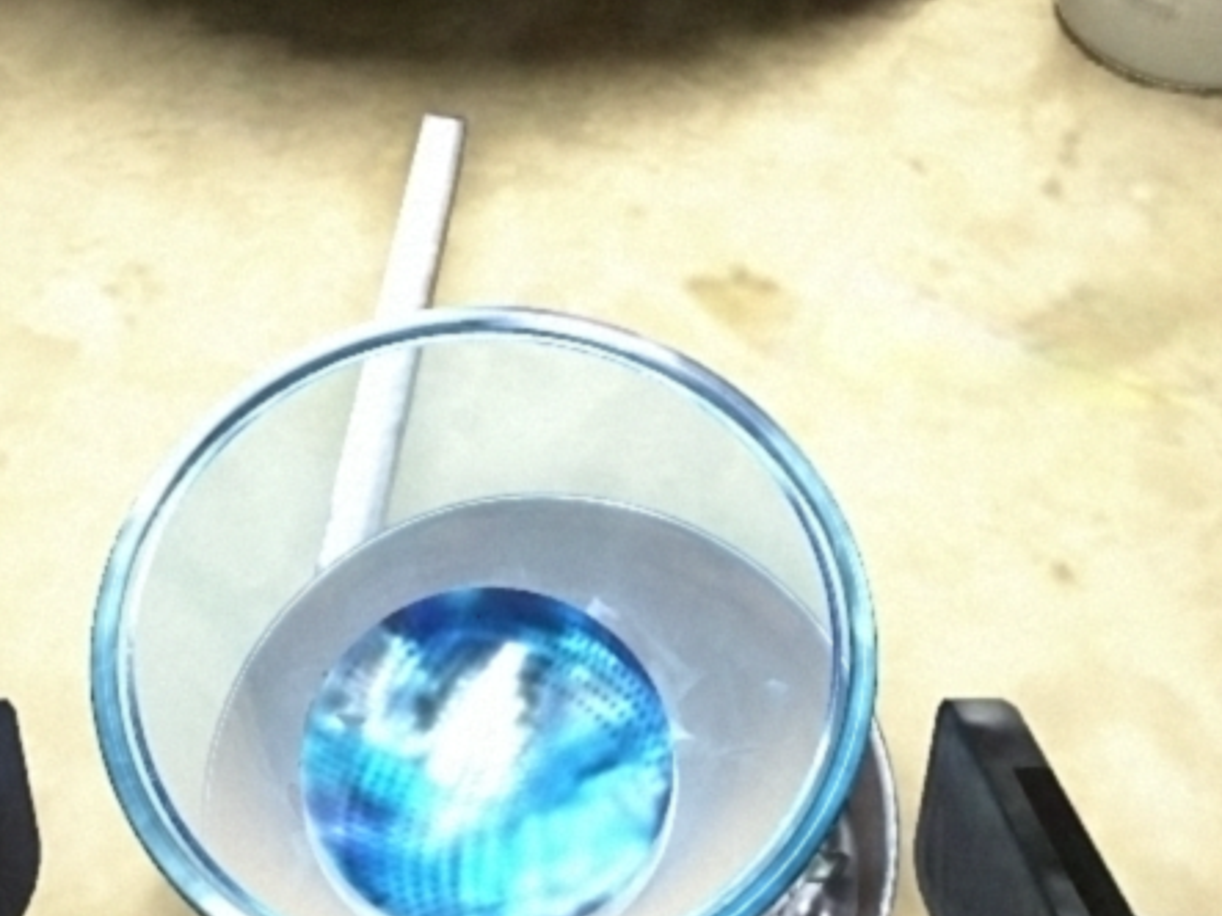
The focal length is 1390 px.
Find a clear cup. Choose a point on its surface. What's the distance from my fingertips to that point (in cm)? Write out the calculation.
Where the fingertips would meet: at (475, 694), depth ≈ 14.5 cm
Clear cup: at (674, 738), depth ≈ 17.8 cm
Forward = object depth - fingertip depth = 17.8 - 14.5 = 3.3 cm
Right of the fingertips ≈ 2.5 cm
Down from the fingertips ≈ 1.2 cm
Straight-line distance = √(forward² + right² + down²) = √(3.3² + 2.5² + 1.2²) = 4.3 cm
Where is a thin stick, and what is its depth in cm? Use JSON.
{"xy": [426, 219], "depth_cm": 26.2}
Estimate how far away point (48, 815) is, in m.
0.20
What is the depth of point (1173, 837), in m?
0.20
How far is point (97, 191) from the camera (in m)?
0.28
